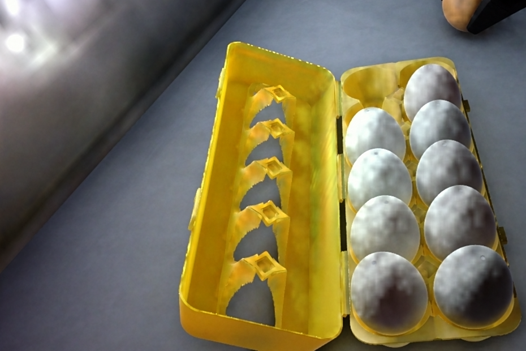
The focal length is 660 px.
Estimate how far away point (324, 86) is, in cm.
55.6
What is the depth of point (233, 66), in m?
0.55
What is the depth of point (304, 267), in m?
0.43
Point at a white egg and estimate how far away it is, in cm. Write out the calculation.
Pixel: (466, 271)
Opposite edges: (473, 245), (473, 328)
Apparent span = 328 - 245 = 83 px
Real span ~ 4.5 cm
Depth = focal length * real span / apparent span = 660 * 4.5 / 83 = 35.8 cm
